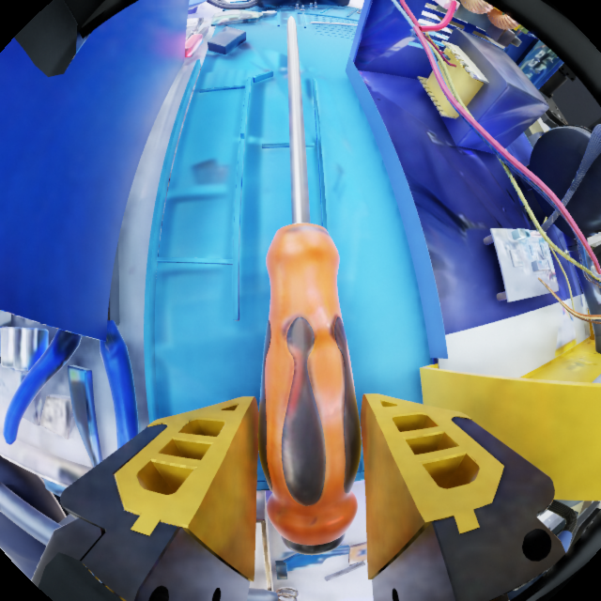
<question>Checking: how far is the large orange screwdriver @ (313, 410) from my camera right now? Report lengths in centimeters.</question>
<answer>6.7 cm.</answer>
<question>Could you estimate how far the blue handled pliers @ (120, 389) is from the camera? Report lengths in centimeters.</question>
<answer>Roughly 9.1 cm from the viewpoint.</answer>
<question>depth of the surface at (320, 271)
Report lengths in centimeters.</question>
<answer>About 7.8 cm.</answer>
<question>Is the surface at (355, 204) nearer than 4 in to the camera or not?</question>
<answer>no</answer>
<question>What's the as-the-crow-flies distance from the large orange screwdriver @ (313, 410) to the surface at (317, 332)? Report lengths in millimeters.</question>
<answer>21 mm</answer>
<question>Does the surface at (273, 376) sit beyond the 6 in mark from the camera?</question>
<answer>no</answer>
